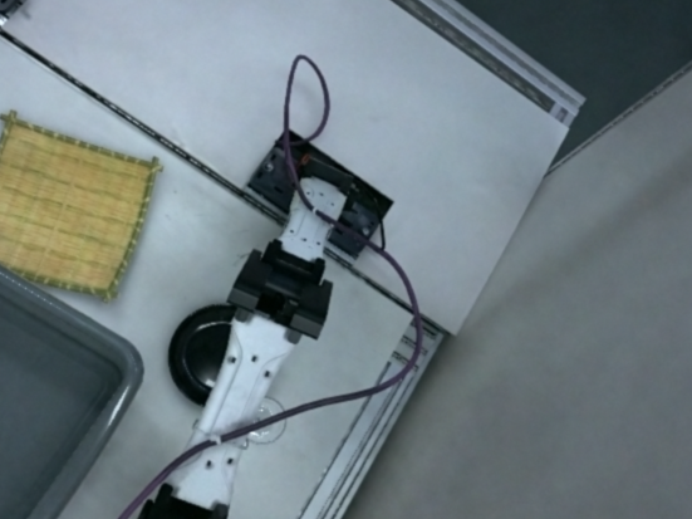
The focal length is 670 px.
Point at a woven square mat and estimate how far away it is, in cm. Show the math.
Pixel: (45, 204)
Opposite edges: (36, 282), (81, 140)
Span in pixels = sqrt((81 - 36)**2 + (282 - 140)**2) = 149 px
Actual span ~ 21.5 cm
Depth = focal length * actual span / span in pixels = 670 * 21.5 / 149 = 96.7 cm
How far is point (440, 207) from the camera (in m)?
1.09
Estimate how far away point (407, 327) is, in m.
1.05
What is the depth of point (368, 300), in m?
1.04
